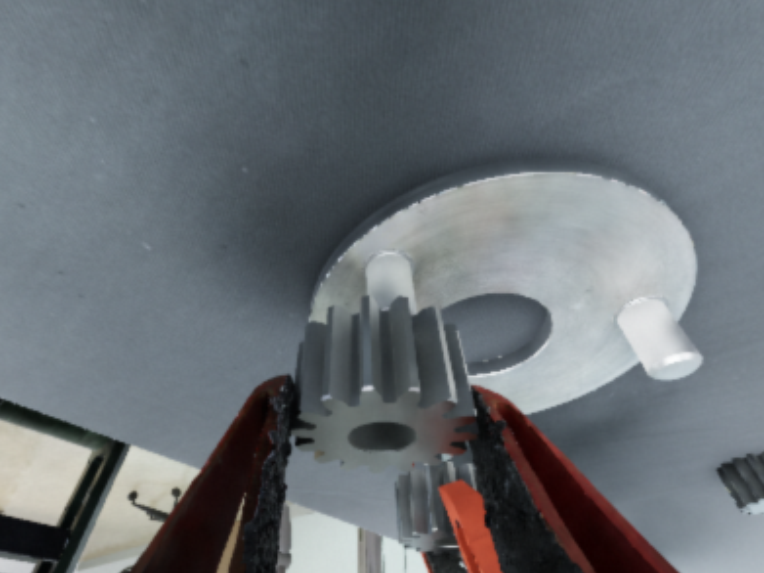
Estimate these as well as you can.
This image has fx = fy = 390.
**Question:** I'm curious how wide the metal gear located at <376, 411> is. (Unit: centimeters) Tell me briefly.
**Answer:** About 3.8 centimeters, judging by the image.

**Question:** Which one is closer to the lens, the silver carrier plate or the metal gear located at <376, 411>, in this image? Tell me briefly.
**Answer:** The metal gear, by the look of it.

